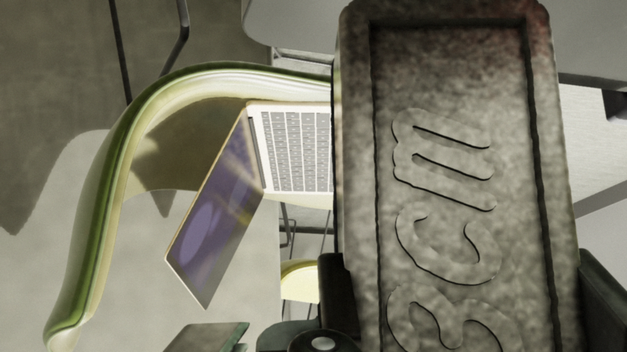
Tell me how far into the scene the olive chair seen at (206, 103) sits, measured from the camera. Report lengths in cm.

about 90.8 cm

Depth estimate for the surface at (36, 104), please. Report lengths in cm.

about 119.2 cm

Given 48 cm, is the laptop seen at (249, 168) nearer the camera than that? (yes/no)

no

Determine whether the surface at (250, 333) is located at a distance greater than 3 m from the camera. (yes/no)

no

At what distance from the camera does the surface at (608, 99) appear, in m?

about 0.346 m

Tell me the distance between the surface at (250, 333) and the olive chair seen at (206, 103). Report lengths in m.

about 0.452 m

